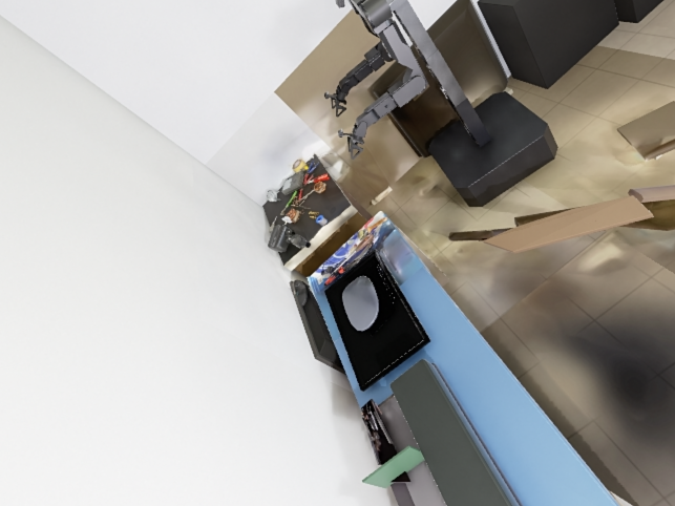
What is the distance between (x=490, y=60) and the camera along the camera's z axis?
2.664 meters

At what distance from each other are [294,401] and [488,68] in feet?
8.212

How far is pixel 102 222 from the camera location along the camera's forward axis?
130.3 cm

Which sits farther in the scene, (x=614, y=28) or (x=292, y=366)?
(x=614, y=28)

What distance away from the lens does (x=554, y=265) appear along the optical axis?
2043mm

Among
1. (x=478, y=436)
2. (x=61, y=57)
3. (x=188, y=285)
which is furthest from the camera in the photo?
(x=61, y=57)

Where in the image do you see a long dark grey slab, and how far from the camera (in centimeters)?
[423,413], 125.9 centimeters

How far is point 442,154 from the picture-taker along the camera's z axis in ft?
8.620

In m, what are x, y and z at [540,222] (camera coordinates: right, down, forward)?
(0.893, -0.138, 1.751)

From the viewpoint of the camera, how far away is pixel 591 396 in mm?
1678

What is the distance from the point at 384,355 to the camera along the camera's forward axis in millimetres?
1554

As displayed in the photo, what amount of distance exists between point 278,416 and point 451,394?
22.37 inches

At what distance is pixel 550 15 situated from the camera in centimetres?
235.4

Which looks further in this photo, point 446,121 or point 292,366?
point 446,121

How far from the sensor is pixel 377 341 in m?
1.609

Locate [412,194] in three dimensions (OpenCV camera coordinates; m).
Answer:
(0.565, -0.444, 2.999)

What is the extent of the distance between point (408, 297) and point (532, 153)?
126.7cm

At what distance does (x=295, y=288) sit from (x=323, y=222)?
1.312 ft
